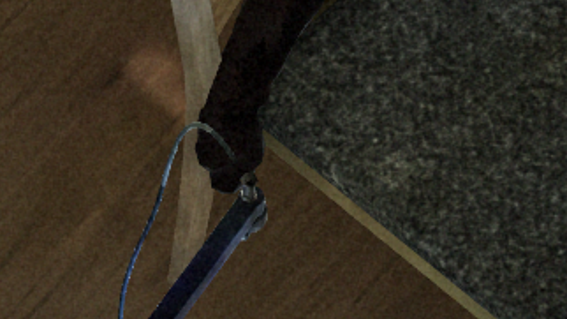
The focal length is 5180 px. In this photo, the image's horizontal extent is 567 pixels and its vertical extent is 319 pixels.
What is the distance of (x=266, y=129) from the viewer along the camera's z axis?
5353 millimetres

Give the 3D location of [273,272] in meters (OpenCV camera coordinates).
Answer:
(-0.011, 0.125, 5.755)

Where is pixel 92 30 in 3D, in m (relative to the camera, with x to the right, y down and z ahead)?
(-0.218, -0.147, 5.922)

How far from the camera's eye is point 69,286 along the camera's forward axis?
18.843 feet

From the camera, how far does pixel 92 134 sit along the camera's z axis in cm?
584.8

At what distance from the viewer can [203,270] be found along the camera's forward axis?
4.298 metres

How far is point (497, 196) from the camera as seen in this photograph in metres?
5.283

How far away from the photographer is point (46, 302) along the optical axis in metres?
5.733

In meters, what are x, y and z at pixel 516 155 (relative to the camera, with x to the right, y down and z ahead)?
(0.239, -0.004, 5.308)

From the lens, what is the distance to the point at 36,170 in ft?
19.104

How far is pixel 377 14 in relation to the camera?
17.712 ft

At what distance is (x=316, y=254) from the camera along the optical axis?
18.920 ft
